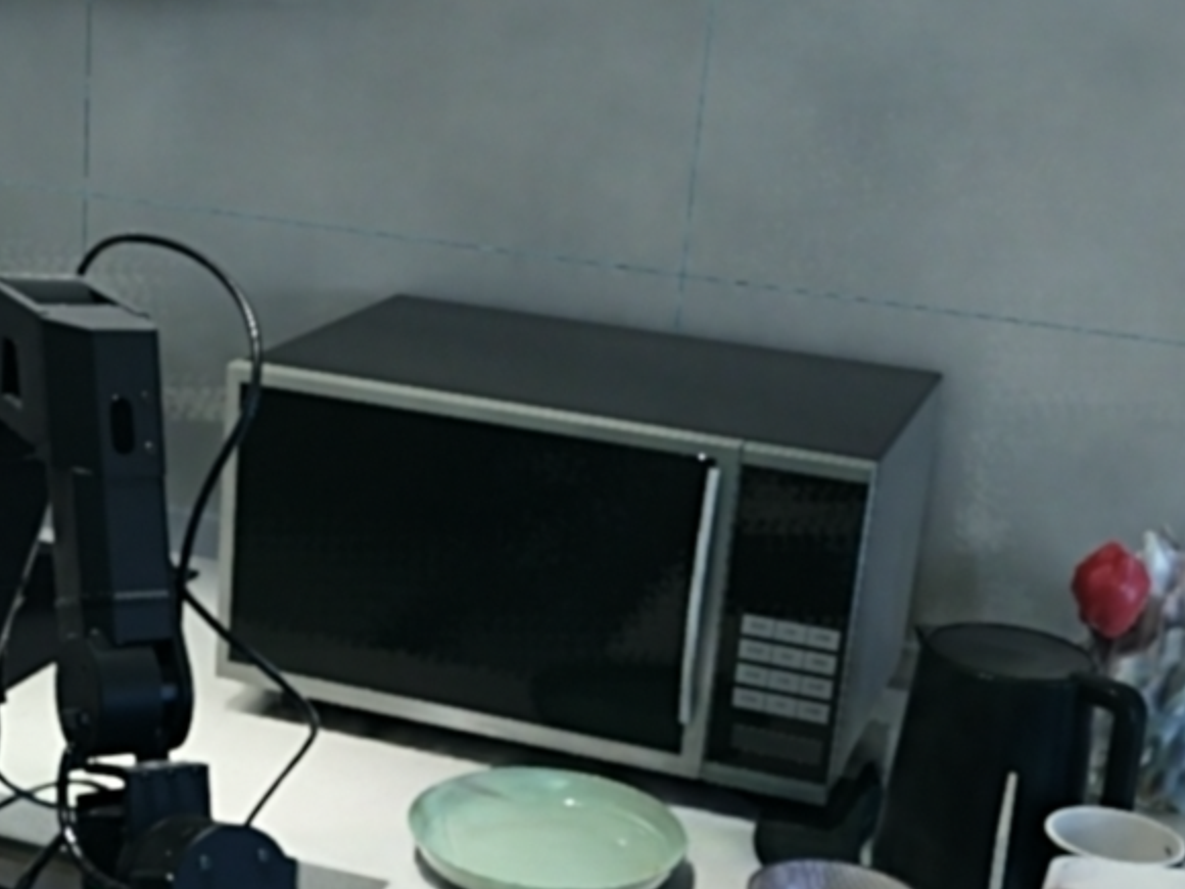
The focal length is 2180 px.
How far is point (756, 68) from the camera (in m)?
1.861
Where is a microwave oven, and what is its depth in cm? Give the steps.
Location: (752, 622)
Edge pixels: (222, 487), (911, 593)
Span in the image = √((911 - 222)² + (593 - 487)²) = 697 px
Actual span ≈ 56.2 cm
Distance = focal length × actual span / span in the image = 2180 × 56.2 / 697 = 175.8 cm
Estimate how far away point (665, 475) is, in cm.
159.7
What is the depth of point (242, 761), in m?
1.707
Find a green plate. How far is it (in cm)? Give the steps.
Location: (487, 851)
Edge pixels: (414, 838), (688, 838)
Span in the image = 688 - 414 = 274 px
Actual span ≈ 19.6 cm
Distance = focal length × actual span / span in the image = 2180 × 19.6 / 274 = 155.9 cm
